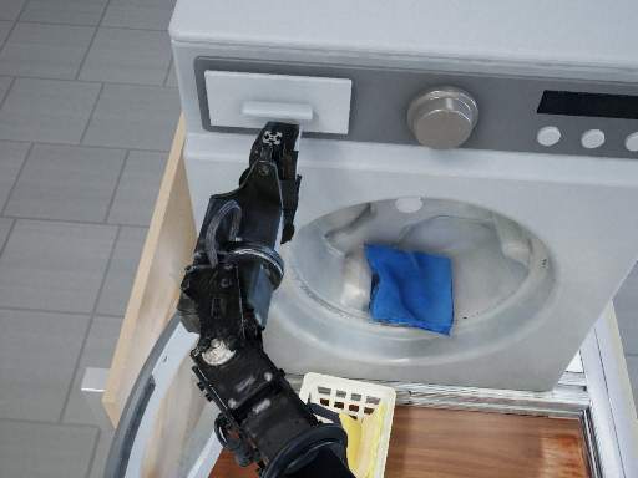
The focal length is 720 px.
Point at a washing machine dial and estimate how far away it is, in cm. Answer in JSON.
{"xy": [451, 112], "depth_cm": 48.6}
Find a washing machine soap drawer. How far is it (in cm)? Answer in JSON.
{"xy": [278, 101], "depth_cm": 50.7}
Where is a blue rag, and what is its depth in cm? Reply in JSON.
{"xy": [419, 295], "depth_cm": 77.8}
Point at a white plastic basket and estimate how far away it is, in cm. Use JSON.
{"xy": [360, 387], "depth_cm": 78.0}
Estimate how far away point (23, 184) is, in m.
2.176
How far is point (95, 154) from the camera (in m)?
2.260
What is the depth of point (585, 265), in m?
0.616
